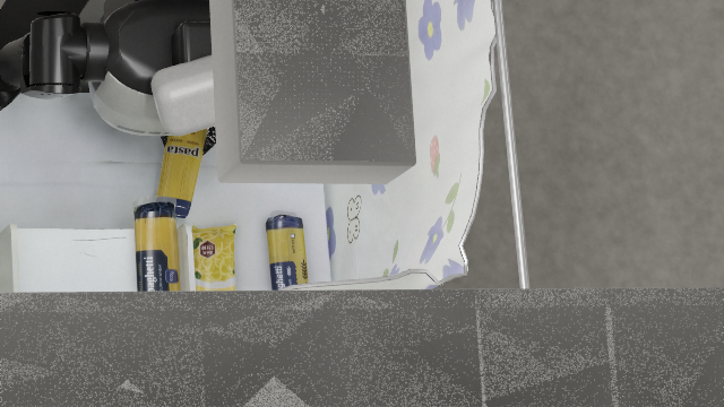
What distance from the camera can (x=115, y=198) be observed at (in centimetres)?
437.6

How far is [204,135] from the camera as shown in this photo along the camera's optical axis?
171.68 inches

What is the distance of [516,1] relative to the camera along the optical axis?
5565mm

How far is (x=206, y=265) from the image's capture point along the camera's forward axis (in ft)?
14.351

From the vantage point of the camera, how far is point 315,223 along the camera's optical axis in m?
4.492

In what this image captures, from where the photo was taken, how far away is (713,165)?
18.504 feet

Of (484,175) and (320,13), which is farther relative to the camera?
(484,175)

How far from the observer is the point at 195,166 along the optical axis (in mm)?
4316

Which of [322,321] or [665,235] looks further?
[665,235]

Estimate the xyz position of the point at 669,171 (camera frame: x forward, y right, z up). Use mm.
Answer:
(5598, 778, 82)

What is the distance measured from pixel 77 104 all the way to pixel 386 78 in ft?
6.749

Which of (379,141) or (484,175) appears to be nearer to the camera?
(379,141)

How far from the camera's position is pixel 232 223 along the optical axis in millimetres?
4439

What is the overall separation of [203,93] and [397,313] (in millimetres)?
1290

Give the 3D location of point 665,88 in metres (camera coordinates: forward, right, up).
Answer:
(5.644, 0.776, 0.293)

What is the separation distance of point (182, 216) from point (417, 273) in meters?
0.833

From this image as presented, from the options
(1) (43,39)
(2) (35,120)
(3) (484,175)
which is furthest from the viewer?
(3) (484,175)

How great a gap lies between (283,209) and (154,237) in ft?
1.686

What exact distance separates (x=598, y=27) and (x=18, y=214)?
6.189 ft

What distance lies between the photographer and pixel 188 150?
4.329 metres

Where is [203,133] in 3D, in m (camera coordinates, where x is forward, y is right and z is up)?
(4.360, -0.313, 0.137)

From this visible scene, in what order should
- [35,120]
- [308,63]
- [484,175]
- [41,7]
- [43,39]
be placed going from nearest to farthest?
[308,63], [43,39], [35,120], [41,7], [484,175]

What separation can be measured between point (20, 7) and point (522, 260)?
168.8 cm
